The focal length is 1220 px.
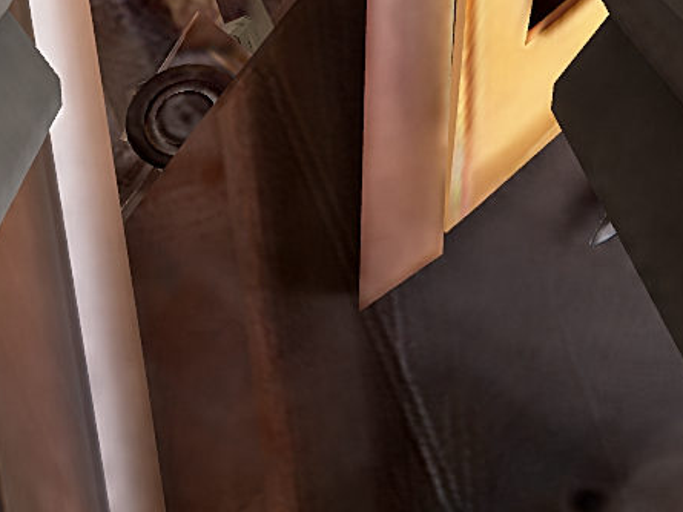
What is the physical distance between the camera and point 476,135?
0.265 m

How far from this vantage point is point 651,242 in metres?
0.087

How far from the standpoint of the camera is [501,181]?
269 mm

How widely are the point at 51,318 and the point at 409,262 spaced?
0.077 metres

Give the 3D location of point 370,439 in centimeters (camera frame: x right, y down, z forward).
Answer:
(0.7, 4.4, 29.3)

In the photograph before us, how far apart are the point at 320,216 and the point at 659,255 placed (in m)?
0.196

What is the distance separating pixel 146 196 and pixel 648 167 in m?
0.196

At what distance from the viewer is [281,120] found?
0.898 ft

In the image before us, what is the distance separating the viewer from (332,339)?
0.941 ft

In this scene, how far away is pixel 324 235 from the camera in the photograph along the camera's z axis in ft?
0.920

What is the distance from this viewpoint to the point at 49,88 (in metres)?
0.113

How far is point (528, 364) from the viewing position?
0.289 meters

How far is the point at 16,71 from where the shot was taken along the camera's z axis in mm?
108

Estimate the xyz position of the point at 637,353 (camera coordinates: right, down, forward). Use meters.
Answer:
(0.069, 0.023, 0.289)

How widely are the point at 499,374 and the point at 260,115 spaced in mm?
83

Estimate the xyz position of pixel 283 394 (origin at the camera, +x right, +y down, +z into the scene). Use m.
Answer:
(-0.014, 0.033, 0.290)
